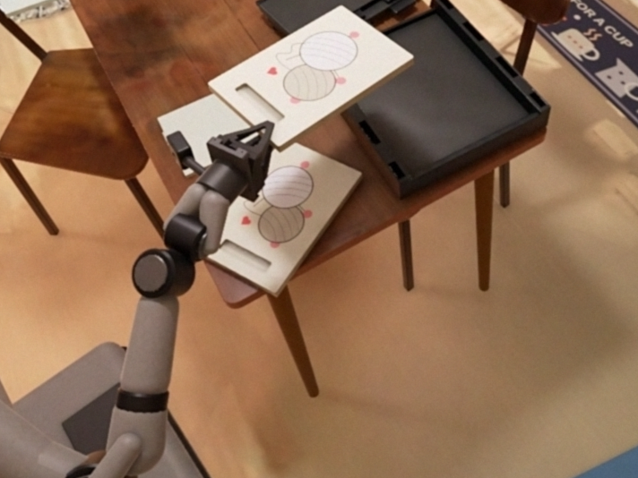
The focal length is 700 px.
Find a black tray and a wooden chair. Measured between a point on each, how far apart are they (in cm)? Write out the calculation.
Black tray: pixel (437, 120), depth ~ 132.8 cm
Wooden chair: pixel (47, 119), depth ~ 180.8 cm
Difference across the image ~ 98.3 cm
Depth difference = 180.8 - 132.8 = 48.0 cm
Total distance = sqrt(difference across the image**2 + depth difference**2) = sqrt(98.3**2 + 48.0**2) = 109.4 cm
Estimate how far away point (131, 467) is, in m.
0.861
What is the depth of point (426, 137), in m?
1.307
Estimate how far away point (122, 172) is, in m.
1.696
